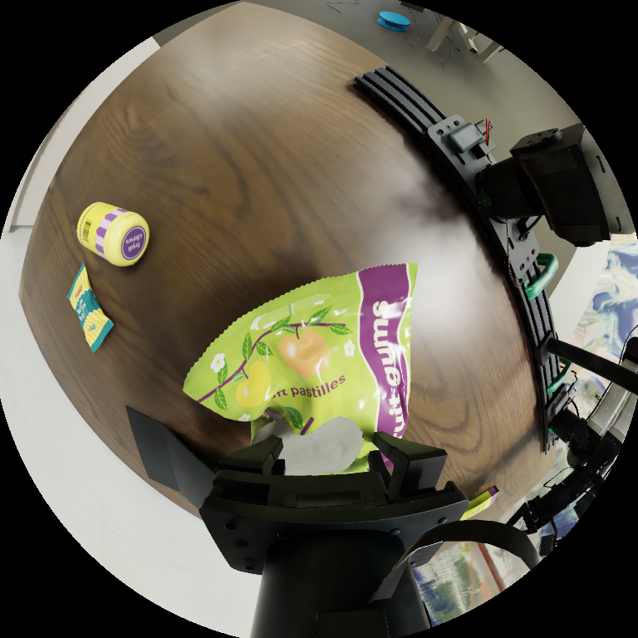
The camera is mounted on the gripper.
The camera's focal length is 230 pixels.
[INFO] sensor-to-spot at column 219, row 446 distance: 26.3 cm
[INFO] which farther the black container box at column 185, row 472 or the yellow snack packet at column 90, row 312: the black container box
[INFO] the spot at column 122, row 282 depth from viewpoint: 20.6 cm
[INFO] deeper of the spot at column 78, row 381 and the spot at column 395, row 368: the spot at column 78, row 381
[INFO] true distance the spot at column 78, row 381 to the yellow cylindrical container at column 122, row 232: 34.3 cm
[INFO] est. distance the spot at column 475, row 422 to the black container box at column 185, row 472: 46.1 cm
[INFO] depth to the yellow cylindrical container at column 122, row 232: 14.6 cm
